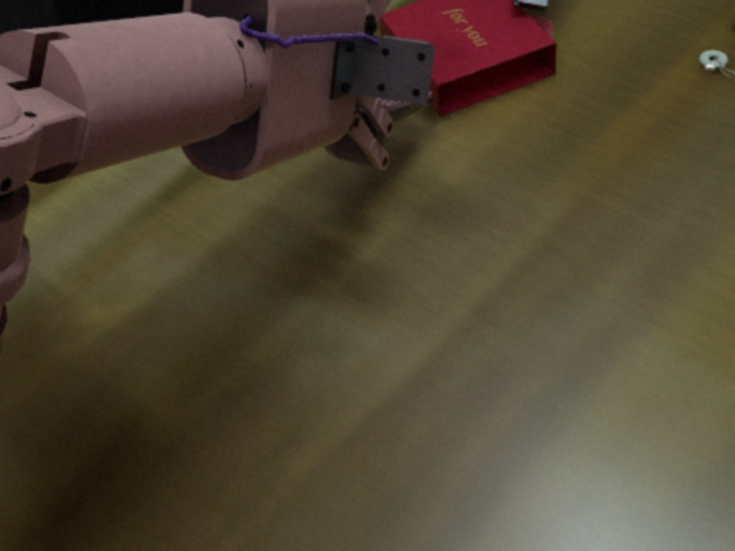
For this image, determine the depth of the spot at pixel (406, 127).

617mm

For this image, determine the depth of the spot at pixel (111, 308).

544mm

For this image, determine the depth of the spot at pixel (271, 276).

546mm

For this image, determine the depth of the spot at pixel (303, 505).

451mm

For this image, determine the depth of the spot at pixel (432, 305).

520mm

For this image, determine the depth of the spot at pixel (244, 484).

462mm

What's the z-distance of the spot at pixel (339, 406) from the camera?

485mm

what is distance between the spot at pixel (244, 484) and the spot at pixel (271, 276)

126mm

